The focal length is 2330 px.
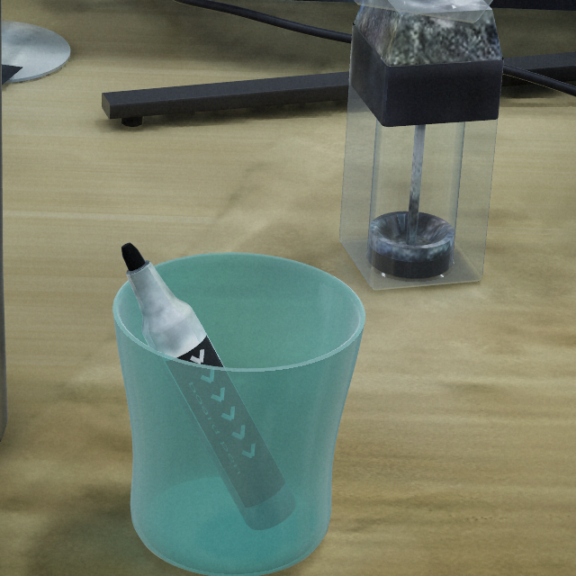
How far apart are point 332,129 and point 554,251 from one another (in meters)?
0.143

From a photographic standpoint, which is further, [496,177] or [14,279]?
[496,177]

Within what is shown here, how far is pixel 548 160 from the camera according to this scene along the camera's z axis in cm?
101.3

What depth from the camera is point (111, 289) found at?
34.87 inches

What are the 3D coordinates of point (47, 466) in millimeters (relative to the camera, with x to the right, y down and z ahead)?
(-80, 59, 771)

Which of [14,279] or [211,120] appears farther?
[211,120]

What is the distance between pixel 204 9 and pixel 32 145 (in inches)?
7.36

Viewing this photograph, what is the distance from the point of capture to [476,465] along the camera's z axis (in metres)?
0.785

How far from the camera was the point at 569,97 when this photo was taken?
107.7cm

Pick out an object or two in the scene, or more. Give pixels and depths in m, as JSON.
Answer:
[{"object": "teal cup", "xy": [274, 443], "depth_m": 0.690}, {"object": "clear rectangular container", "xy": [404, 104], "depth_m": 0.859}]

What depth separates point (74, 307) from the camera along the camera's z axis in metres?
0.871

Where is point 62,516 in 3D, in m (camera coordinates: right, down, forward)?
(-0.072, 0.073, 0.745)

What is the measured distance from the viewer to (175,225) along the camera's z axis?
3.076ft

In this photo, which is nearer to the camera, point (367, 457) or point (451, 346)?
point (367, 457)

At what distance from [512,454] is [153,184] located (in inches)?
9.59

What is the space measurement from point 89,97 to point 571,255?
9.69 inches

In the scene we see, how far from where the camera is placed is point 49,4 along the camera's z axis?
1152mm

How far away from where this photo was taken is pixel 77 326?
85.9cm
